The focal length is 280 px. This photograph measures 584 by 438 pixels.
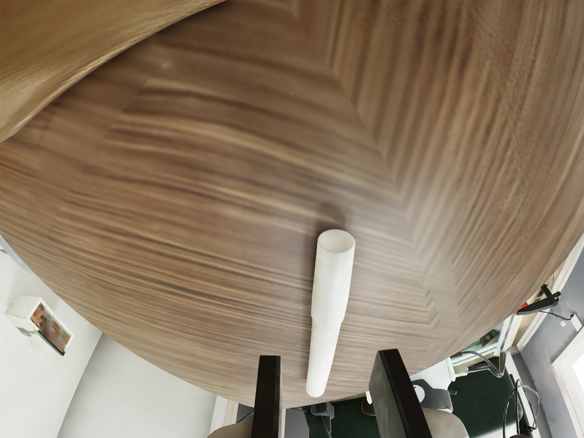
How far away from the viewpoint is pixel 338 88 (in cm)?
7.7

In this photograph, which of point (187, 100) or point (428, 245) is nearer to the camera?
point (187, 100)

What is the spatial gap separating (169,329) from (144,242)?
0.236ft

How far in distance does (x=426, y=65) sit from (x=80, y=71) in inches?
4.14

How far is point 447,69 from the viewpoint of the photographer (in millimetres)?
70

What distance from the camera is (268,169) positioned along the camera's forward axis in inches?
3.66

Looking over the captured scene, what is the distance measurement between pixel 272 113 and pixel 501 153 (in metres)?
0.086

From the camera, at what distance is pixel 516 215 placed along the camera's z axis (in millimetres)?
101

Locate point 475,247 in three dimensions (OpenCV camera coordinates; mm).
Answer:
(85, 13, 111)

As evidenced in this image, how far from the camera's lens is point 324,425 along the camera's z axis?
53.4 cm

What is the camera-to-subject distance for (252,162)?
9.2cm

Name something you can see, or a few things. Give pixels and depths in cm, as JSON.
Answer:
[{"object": "white marker", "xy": [319, 376], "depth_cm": 15.5}]

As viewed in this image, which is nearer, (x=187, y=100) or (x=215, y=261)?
(x=187, y=100)

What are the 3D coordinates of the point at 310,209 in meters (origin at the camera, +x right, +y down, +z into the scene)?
(0.007, -0.003, 0.102)

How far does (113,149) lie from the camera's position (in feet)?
0.290

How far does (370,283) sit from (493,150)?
0.257 ft

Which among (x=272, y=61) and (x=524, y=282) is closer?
(x=272, y=61)

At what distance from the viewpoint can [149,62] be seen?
71mm
